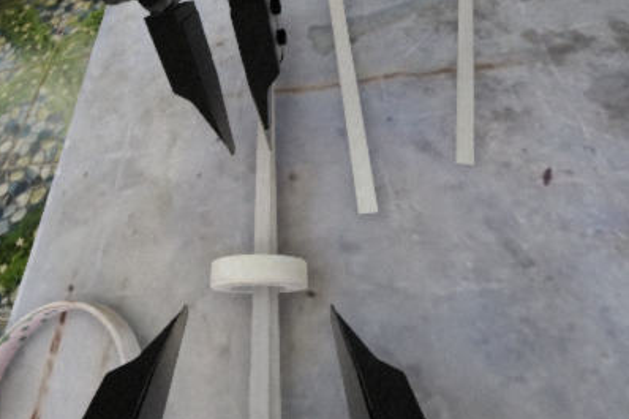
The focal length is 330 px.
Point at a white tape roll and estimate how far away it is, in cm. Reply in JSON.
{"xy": [291, 271], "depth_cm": 12.6}
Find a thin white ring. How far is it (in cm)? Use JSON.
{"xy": [124, 339], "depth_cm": 15.3}
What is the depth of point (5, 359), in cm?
17.1
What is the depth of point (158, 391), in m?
0.09
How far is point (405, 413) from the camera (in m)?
0.07
